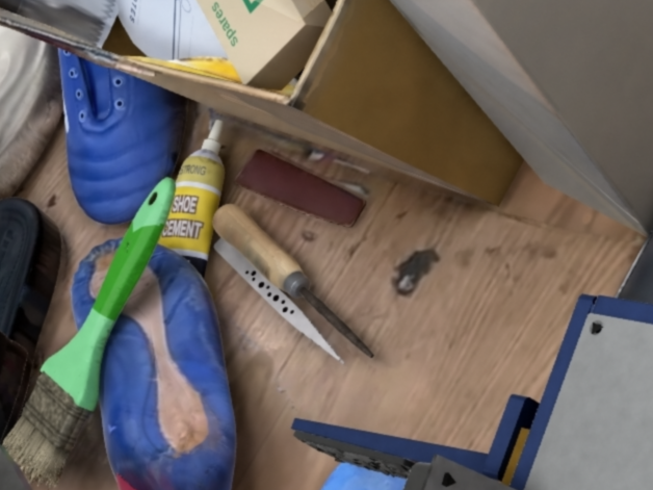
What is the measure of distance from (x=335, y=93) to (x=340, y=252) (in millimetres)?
205

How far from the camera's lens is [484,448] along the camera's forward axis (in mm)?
1249

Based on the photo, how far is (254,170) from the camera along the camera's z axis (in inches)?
56.12

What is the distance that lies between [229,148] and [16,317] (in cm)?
17.6

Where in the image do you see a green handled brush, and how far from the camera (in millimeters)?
(43,457), 1326 millimeters

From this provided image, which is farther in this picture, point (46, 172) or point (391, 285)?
point (46, 172)

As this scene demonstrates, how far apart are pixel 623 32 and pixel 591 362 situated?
0.565 meters

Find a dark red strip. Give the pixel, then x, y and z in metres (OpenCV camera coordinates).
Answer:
[301,194], at (-0.016, -0.032, 1.397)

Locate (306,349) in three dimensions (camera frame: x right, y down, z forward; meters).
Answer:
(-0.012, 0.063, 1.342)

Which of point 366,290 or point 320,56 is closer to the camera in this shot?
point 320,56

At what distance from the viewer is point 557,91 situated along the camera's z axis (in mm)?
1150

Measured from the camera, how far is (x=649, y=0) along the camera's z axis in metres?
1.191

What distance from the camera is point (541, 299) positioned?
4.187 feet

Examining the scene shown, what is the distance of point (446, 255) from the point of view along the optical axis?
1.323m

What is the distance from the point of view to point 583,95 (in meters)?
1.169

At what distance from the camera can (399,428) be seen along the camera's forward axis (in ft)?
4.208

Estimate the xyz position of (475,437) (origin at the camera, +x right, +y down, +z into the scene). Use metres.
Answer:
(0.084, 0.109, 1.255)

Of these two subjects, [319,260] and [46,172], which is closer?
[319,260]

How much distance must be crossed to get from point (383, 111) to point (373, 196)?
0.167m

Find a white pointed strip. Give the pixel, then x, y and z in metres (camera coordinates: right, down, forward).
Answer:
[268, 288], at (-0.036, 0.027, 1.372)
